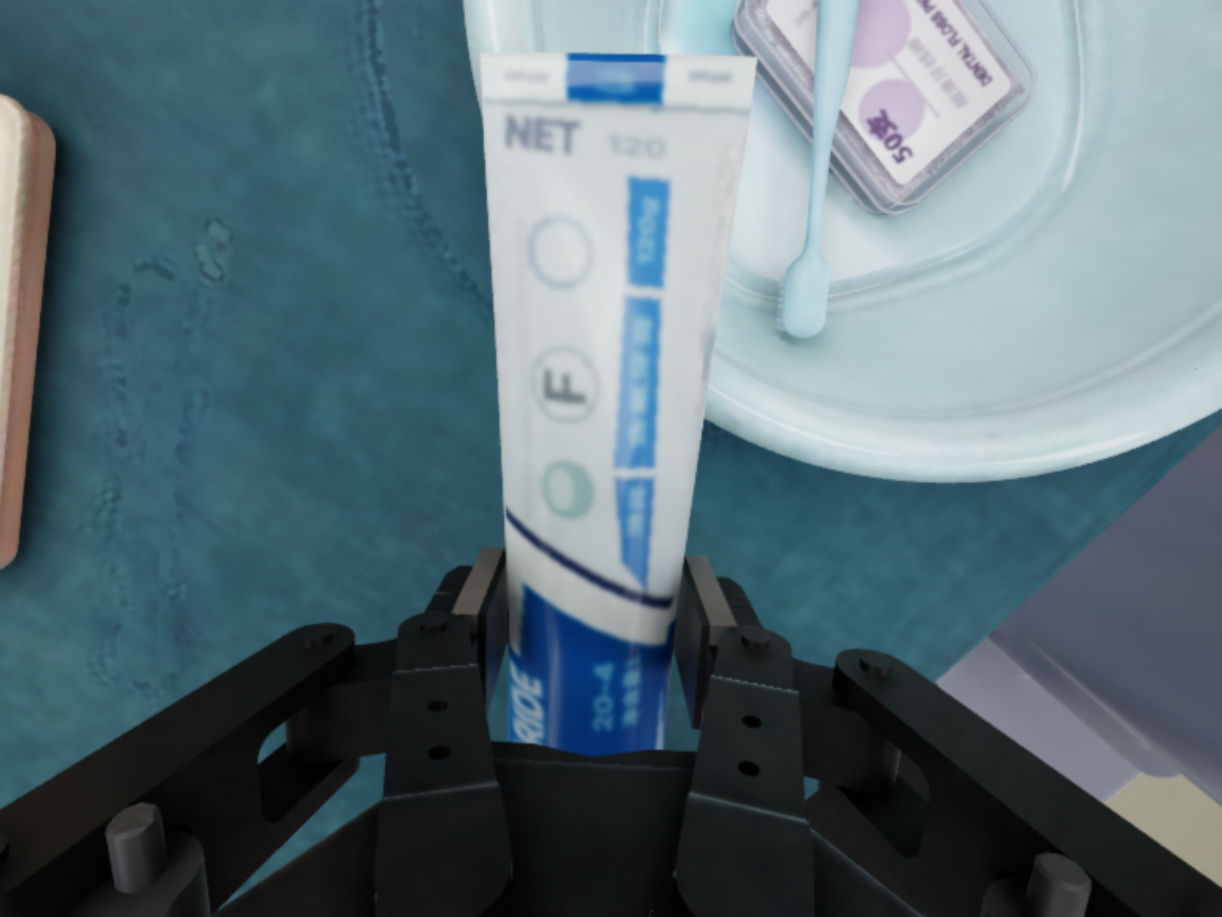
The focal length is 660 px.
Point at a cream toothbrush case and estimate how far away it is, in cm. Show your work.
Location: (24, 401)
Edges: (11, 561), (41, 119)
Span in the image = sqrt((41 - 11)^2 + (561 - 119)^2) = 443 px
Physical span ≈ 19.2 cm
Distance from the camera = focal length * physical span / span in the image = 660 * 19.2 / 443 = 28.6 cm
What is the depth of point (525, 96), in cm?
13.0
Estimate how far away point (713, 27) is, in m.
0.245
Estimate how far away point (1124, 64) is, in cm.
23.7
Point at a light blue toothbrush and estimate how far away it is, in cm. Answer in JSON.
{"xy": [834, 53], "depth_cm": 21.6}
